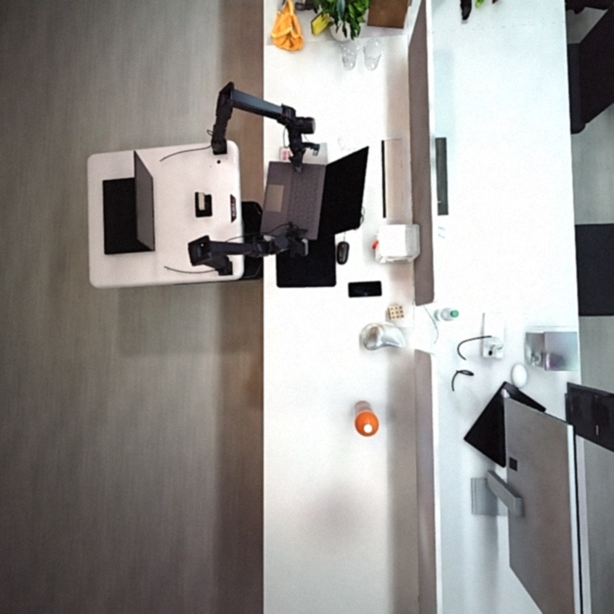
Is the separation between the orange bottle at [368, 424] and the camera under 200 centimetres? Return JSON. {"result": true}
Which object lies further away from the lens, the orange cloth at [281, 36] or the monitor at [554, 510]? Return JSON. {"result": "orange cloth"}
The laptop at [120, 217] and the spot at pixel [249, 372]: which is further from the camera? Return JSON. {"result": "spot at pixel [249, 372]"}
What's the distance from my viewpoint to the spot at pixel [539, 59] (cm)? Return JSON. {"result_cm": 162}
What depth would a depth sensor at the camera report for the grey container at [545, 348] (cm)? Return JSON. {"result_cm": 141}
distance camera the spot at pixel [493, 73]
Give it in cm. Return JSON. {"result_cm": 164}
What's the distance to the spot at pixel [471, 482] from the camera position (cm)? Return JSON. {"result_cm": 156}
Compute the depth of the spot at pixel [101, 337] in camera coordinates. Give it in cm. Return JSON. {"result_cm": 254}
